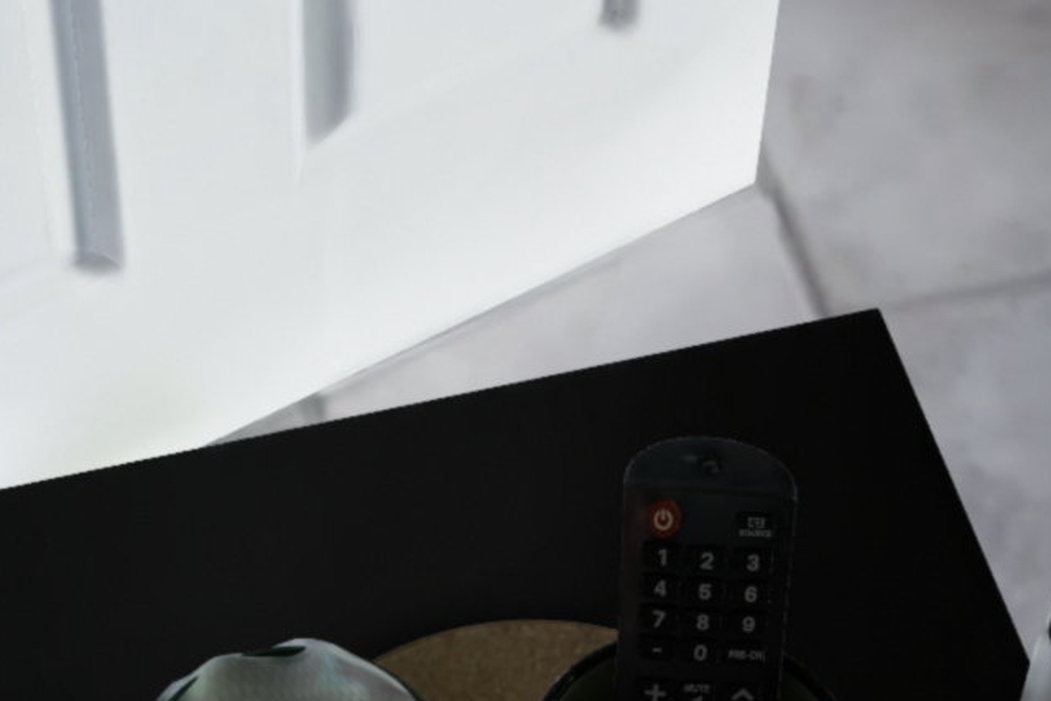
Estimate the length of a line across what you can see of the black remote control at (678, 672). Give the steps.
Actual size ≈ 4.3 cm
Endpoints: (615, 669), (781, 679)
Size in the image = √((781 − 615)² + (679 − 669)²) = 166 px
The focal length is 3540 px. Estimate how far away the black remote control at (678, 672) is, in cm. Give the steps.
Depth = focal length × actual size ÷ size in the image = 3540 × 4.3 ÷ 166 = 91.7 cm
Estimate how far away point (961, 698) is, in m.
1.067
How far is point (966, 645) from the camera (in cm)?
107.7
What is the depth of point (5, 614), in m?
1.097
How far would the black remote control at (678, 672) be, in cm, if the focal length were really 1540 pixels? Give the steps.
Depth = focal length × actual size ÷ size in the image = 1540 × 4.3 ÷ 166 = 39.9 cm
